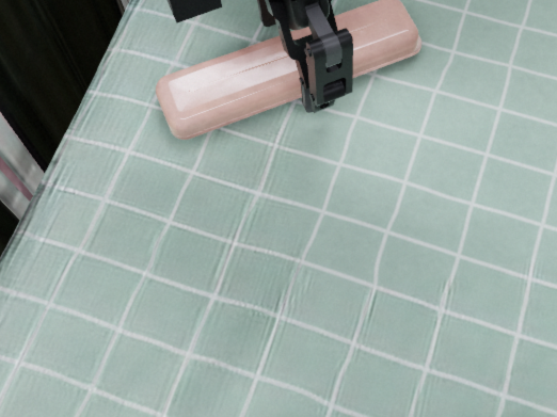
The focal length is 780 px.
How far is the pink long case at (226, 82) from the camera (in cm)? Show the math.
Physical size: about 4.5 cm
Edge pixels: (218, 57), (239, 117)
Size in the image = sqrt((239 - 218)^2 + (117 - 57)^2) = 64 px
Depth = focal length * physical size / size in the image = 780 * 4.5 / 64 = 54.8 cm
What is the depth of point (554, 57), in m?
0.58
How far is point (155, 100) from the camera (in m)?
0.56
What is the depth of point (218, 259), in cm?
50.8
